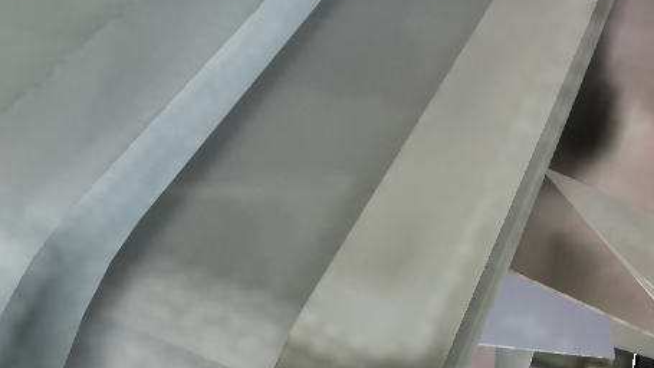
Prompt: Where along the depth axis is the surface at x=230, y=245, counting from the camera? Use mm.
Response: That's 175 mm.

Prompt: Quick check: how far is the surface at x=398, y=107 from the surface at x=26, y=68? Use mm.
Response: About 81 mm.

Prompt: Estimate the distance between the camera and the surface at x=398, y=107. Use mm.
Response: Its depth is about 214 mm.

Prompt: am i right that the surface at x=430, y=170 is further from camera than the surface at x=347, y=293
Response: yes

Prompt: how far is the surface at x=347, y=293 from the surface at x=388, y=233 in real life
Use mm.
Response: 16 mm

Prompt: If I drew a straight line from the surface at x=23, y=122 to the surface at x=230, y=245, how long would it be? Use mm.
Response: approx 42 mm

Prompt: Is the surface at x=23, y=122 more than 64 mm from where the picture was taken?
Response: yes

